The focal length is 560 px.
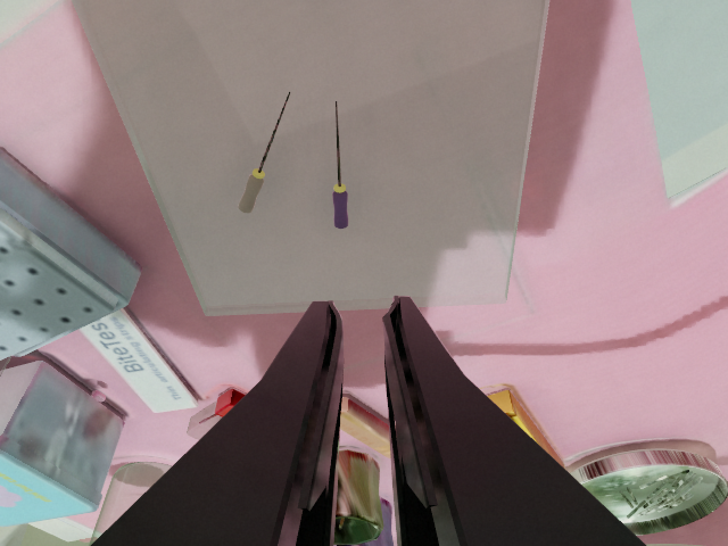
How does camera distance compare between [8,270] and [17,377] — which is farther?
[17,377]

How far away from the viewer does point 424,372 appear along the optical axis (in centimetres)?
8.2

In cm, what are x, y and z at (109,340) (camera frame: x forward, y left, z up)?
(18.3, 8.2, -2.2)

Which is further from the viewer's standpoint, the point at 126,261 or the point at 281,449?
the point at 126,261

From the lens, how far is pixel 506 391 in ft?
0.67

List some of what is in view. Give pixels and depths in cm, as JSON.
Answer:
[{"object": "white articulating paper booklet", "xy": [130, 349], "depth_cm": 18.6}]

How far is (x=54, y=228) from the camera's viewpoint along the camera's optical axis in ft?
0.46

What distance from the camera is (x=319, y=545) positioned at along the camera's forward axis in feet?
0.31

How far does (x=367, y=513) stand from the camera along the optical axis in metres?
0.22

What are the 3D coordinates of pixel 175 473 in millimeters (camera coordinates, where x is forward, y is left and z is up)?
(61, 21, -22)

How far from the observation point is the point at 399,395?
0.08 meters

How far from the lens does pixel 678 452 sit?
0.23 meters

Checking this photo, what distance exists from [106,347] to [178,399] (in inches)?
1.37

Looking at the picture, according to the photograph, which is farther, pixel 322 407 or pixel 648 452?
pixel 648 452

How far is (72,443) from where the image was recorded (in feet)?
0.63

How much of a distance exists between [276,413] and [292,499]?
0.045 ft

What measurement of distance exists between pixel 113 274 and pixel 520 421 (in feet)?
0.47

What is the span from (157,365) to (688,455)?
0.21 m
